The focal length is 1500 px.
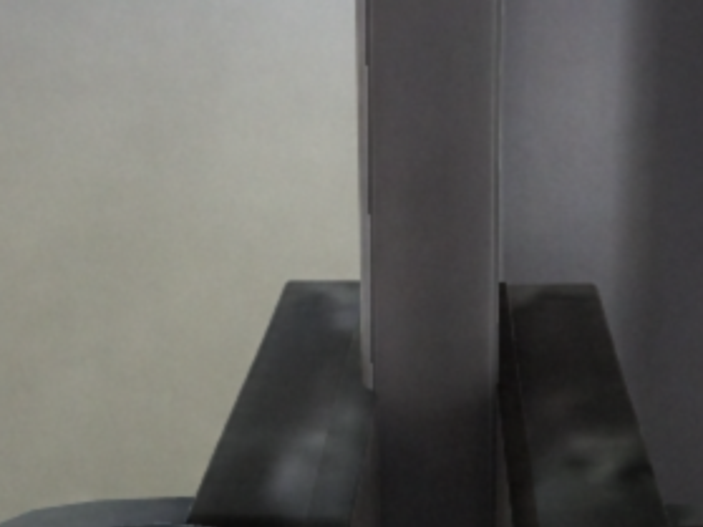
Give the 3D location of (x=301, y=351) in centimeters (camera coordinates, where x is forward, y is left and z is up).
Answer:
(8.2, 0.3, -0.5)

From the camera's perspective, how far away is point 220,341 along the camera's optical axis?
198mm

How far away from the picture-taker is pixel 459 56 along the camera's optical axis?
0.238ft

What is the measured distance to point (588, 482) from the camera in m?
0.067

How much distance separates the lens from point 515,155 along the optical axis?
102mm

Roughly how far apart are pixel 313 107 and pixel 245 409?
12.3 cm

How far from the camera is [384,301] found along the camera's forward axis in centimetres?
7.5

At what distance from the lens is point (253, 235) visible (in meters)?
0.196

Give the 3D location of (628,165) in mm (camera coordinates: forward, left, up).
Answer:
(104, -19, 7)

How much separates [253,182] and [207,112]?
0.43 inches

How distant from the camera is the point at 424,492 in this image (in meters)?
0.079

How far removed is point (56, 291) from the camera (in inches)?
7.49

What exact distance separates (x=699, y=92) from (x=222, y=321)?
0.342 ft

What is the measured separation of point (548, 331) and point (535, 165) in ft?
0.066

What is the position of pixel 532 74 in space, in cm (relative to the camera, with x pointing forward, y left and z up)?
(10.0, -1.2, 1.3)

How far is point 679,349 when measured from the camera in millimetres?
110

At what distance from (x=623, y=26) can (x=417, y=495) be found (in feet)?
0.127
